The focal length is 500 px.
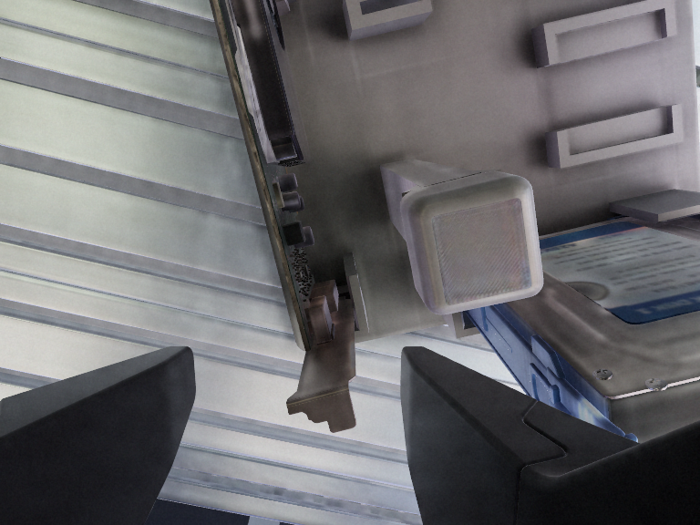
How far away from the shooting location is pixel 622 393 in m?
0.117

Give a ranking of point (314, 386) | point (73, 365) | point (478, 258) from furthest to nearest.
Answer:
point (73, 365), point (314, 386), point (478, 258)

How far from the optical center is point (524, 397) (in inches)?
2.40

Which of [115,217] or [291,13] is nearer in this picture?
[291,13]

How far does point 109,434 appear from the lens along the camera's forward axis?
65 millimetres

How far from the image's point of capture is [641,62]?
242 millimetres

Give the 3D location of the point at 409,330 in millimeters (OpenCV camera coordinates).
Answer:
(32, 36, 270)

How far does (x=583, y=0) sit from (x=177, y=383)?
9.79 inches

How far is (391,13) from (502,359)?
0.148 metres

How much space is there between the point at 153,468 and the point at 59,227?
225 mm

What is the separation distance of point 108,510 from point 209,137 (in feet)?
0.698

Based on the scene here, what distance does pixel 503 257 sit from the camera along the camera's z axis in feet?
0.384

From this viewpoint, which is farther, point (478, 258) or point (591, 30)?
point (591, 30)

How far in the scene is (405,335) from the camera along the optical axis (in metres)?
0.280

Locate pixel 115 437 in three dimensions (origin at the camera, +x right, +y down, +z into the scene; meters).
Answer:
(-0.031, 0.023, 0.066)

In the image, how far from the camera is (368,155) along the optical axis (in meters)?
0.248

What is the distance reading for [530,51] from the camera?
23.9 centimetres

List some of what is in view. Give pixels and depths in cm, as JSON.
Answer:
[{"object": "graphics card", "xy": [256, 93], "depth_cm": 16.7}]
